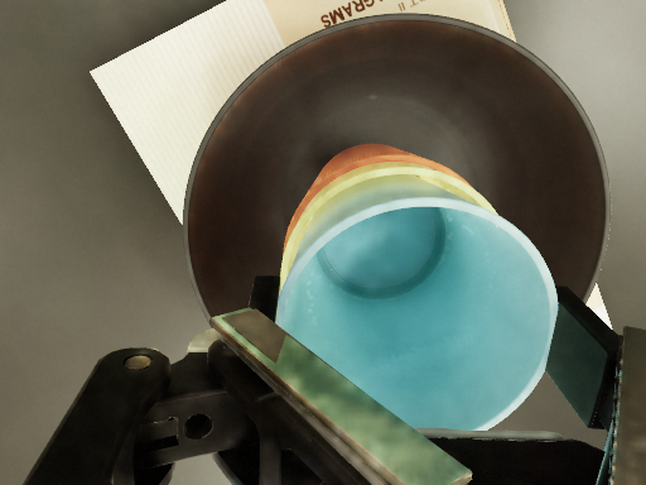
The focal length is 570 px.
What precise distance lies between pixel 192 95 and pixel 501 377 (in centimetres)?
18.8

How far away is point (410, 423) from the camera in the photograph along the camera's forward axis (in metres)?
0.174

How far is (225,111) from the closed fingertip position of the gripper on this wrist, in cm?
9.5

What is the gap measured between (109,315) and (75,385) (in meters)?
0.058

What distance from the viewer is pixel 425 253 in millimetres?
231

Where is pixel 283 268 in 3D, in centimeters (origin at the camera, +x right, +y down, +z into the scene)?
(-1.3, 0.8, 18.5)

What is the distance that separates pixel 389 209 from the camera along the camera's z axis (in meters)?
0.141

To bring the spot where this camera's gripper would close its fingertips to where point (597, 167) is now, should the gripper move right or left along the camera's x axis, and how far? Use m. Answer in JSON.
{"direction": "right", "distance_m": 0.082}

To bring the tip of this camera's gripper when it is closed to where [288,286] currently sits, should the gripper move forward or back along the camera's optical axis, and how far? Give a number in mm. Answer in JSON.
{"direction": "back", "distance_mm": 26}

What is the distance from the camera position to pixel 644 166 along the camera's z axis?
33.3 centimetres

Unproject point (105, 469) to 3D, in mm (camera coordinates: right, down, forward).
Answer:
(-32, 33, 83)

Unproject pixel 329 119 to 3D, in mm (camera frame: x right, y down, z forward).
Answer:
(3, -58, 270)

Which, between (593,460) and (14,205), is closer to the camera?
(593,460)

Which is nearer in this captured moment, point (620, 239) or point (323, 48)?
point (323, 48)

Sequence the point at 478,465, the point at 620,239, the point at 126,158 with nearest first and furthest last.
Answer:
the point at 478,465 → the point at 126,158 → the point at 620,239

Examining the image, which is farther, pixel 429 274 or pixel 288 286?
pixel 429 274

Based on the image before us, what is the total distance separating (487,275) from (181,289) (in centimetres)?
21.5

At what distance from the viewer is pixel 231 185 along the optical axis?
259mm

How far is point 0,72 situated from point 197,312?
0.172 m

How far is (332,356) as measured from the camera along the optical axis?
190 millimetres

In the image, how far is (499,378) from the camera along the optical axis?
171 millimetres

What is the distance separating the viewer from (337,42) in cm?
22.1

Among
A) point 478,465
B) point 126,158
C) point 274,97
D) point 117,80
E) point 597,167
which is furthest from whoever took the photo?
point 126,158

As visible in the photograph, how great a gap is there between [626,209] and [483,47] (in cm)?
18.2

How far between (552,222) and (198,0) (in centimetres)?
20.8

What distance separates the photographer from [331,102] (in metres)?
0.265

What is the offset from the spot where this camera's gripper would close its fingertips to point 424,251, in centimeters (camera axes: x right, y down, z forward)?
(1.7, -1.3, 5.8)
